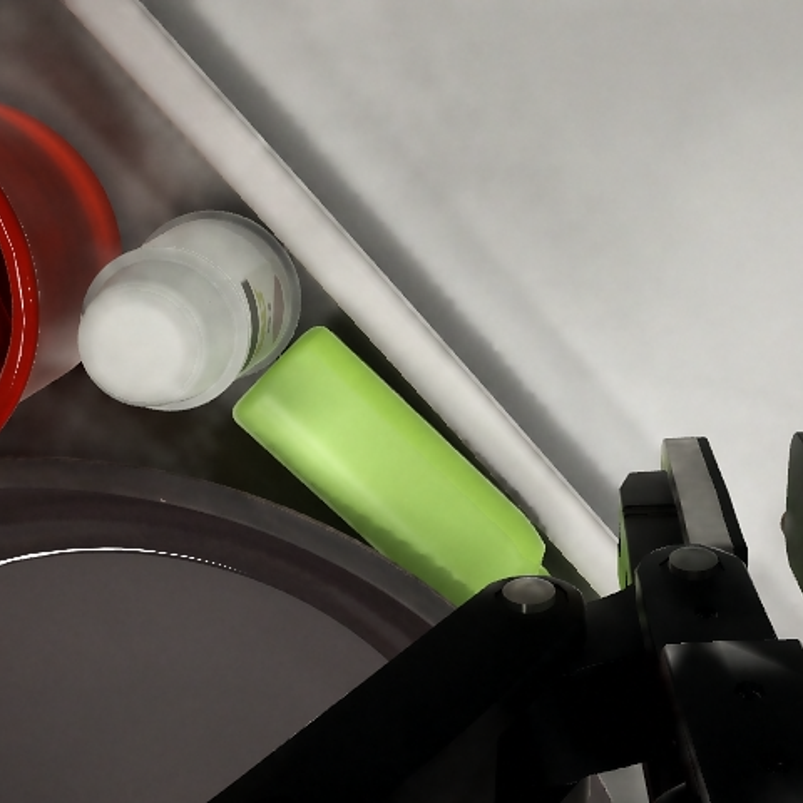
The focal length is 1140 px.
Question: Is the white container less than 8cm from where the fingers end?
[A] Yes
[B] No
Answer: [B] No

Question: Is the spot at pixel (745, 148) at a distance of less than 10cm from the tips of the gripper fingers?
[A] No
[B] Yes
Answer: [A] No

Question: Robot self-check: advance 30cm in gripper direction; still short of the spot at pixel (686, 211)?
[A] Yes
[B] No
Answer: [B] No

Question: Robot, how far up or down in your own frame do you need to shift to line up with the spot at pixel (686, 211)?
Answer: 1.3cm up.

